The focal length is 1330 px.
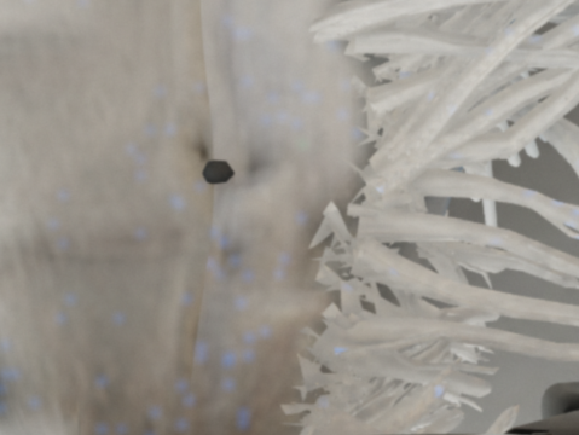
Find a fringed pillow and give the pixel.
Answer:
(255, 68)

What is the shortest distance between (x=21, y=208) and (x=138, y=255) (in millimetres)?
23

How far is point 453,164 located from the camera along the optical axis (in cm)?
19.3

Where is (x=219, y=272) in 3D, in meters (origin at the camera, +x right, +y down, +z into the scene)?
(-0.010, 0.007, 0.180)

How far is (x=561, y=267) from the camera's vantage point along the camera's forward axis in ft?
0.59

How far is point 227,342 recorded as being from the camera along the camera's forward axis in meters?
0.17

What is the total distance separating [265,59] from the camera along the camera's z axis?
194 millimetres

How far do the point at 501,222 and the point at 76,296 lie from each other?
0.41 m

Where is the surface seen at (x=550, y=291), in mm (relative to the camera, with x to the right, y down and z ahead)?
(111, 32, 570)

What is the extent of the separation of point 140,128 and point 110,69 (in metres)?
0.01

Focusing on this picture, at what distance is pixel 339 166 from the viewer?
191 mm

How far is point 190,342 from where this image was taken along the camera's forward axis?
0.567ft

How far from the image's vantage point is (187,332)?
173mm

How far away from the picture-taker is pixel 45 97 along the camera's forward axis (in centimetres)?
20.7
